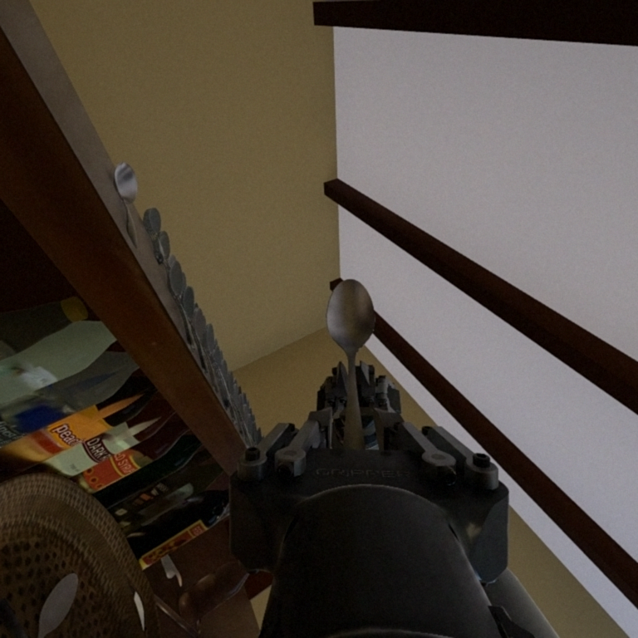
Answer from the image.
which farther the silver spoon @ (358, 328) or the dark bottle @ (213, 504)	dark bottle
closest to lens, the slim bottle @ (42, 320) or the surface at (396, 441)	surface at (396, 441)
depth to the surface at (353, 473) (centimetres)	11
farther of the surface at (552, 20) and the surface at (352, 475)	surface at (552, 20)
the surface at (50, 407) distance to camera (centimetres)	43
the surface at (13, 609) depth value (centimetres)	40
